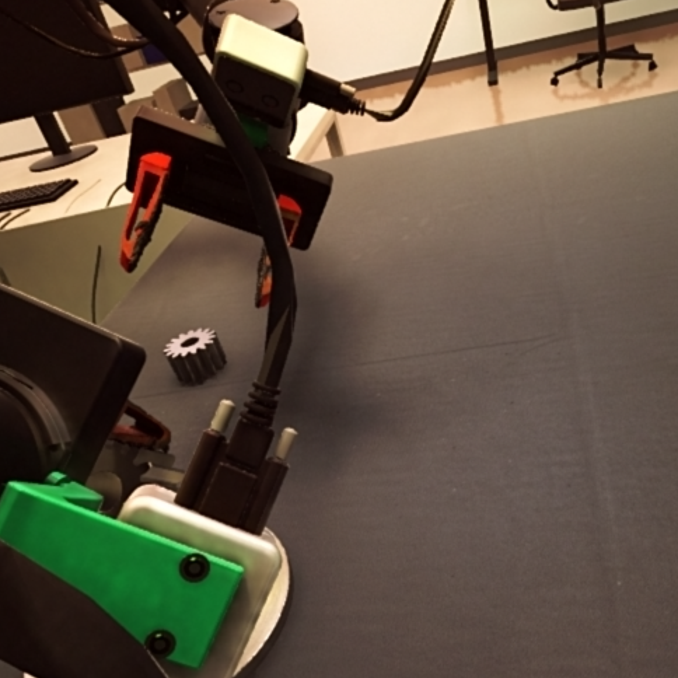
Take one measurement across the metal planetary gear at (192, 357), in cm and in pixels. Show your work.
Physical size: about 4.1 cm
Edges: (171, 368), (219, 344)
Size in pixels = sqrt((219 - 171)^2 + (368 - 344)^2) = 54 px
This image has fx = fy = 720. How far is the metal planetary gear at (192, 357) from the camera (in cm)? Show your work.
Distance from the camera = focal length * physical size / size in pixels = 720 * 4.1 / 54 = 54.7 cm
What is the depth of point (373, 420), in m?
0.477
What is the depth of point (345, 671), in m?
0.325
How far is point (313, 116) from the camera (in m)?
1.861
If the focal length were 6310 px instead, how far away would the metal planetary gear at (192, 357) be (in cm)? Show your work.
Distance from the camera = focal length * physical size / size in pixels = 6310 * 4.1 / 54 = 479.1 cm
